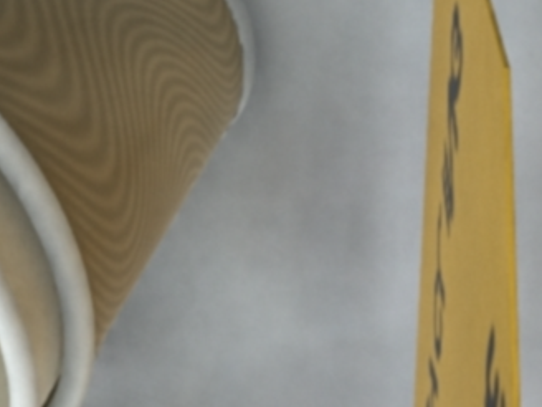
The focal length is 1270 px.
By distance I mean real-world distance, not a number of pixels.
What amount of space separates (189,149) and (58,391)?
0.171 ft

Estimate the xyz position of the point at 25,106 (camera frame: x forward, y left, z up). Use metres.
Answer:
(0.174, 0.033, 0.013)

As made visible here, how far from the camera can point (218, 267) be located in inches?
11.02

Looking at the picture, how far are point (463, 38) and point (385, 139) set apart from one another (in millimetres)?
103

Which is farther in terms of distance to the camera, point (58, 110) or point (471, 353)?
point (58, 110)

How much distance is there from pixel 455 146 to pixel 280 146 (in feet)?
0.353

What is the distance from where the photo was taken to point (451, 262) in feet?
0.508

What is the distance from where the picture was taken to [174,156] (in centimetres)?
21.0

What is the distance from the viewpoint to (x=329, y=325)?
27.5 cm

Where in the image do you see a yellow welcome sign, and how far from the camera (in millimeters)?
(468,202), 137 millimeters

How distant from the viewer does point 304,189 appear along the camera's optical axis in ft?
0.852

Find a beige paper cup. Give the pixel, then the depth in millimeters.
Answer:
[83, 76], 189 millimeters

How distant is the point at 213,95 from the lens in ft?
0.747

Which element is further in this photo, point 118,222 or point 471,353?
point 118,222

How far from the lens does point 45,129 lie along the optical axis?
176mm

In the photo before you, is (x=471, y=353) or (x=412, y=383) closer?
(x=471, y=353)

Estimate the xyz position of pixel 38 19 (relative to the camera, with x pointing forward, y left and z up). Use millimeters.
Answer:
(189, 34, 27)

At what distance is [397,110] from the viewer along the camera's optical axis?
241 millimetres
